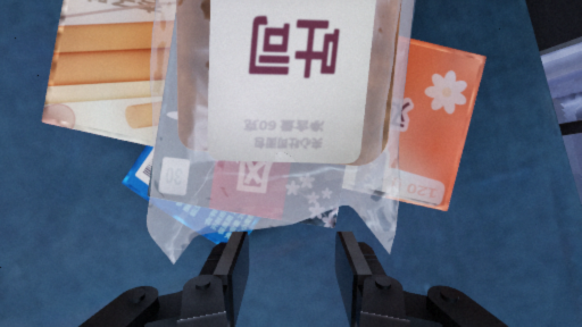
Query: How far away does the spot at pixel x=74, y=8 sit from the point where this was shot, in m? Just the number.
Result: 0.160
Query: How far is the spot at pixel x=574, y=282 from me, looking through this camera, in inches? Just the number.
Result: 11.3
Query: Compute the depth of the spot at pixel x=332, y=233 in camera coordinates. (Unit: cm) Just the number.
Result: 27.7
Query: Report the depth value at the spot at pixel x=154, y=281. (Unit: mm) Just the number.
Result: 275
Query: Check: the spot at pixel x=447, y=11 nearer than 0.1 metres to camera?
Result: no
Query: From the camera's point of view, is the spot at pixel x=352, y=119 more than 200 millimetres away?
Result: no
